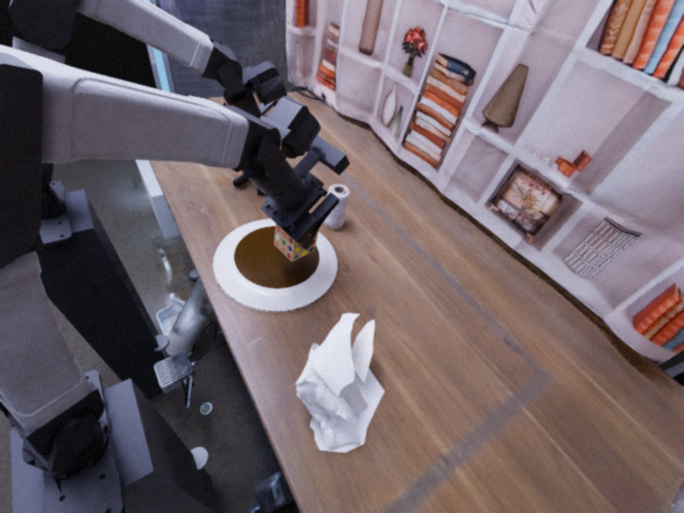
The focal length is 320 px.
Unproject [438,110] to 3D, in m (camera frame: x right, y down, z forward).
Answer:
(0.260, -0.391, 0.865)

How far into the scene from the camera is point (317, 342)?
57.7 centimetres

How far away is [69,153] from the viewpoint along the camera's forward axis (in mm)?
213

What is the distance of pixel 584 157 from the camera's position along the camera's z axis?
0.626m

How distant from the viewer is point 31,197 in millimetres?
195

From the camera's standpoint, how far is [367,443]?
48.2 centimetres

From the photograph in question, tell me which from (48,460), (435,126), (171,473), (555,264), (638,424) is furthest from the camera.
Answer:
(435,126)

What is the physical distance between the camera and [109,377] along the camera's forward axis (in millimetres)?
1278

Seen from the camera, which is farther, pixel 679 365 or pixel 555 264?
pixel 679 365

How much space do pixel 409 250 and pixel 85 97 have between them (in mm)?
662

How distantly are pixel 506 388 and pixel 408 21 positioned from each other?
3.017 ft

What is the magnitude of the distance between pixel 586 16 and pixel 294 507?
1508 millimetres

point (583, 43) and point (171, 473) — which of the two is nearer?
point (171, 473)

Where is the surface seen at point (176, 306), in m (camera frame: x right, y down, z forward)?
(-0.755, 0.230, 1.473)

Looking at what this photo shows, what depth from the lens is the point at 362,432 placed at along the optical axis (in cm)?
48.9

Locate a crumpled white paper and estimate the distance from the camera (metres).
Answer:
(340, 425), 0.466 metres

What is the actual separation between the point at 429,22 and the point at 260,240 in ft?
2.272

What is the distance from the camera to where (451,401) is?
1.789ft
